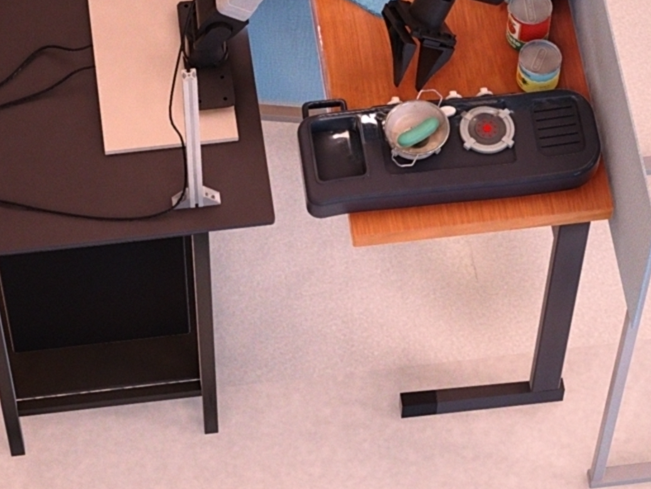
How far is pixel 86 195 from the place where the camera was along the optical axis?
4.028 m

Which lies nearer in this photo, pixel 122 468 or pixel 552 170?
pixel 552 170

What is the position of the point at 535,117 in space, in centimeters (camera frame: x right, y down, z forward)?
(31.8, -19.2, 405.4)

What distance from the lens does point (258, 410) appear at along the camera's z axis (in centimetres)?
464.6

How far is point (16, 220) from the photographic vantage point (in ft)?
13.138

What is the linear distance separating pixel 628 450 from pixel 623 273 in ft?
2.129

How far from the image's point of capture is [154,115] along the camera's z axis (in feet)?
13.424

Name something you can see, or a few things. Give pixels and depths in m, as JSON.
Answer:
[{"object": "black toy stove", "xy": [557, 136], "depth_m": 4.037}]

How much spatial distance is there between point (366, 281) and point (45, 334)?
2.095 ft

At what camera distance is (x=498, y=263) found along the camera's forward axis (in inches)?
189.03

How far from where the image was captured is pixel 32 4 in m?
4.206

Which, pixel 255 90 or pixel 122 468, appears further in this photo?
pixel 122 468

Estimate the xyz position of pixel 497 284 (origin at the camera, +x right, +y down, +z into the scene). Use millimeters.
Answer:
(308, 71, 4779)

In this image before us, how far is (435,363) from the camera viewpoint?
184.90 inches

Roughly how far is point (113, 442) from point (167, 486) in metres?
0.128

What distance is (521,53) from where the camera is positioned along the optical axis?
13.459ft

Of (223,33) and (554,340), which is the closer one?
(223,33)

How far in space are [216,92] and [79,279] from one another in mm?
429
